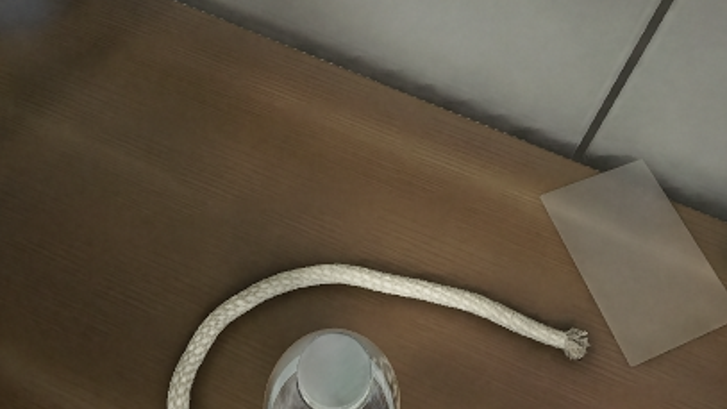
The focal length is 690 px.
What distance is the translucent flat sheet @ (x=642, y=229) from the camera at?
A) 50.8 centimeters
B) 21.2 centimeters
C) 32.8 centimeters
A
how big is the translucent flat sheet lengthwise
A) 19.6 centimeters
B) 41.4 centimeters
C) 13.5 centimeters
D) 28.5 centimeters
C
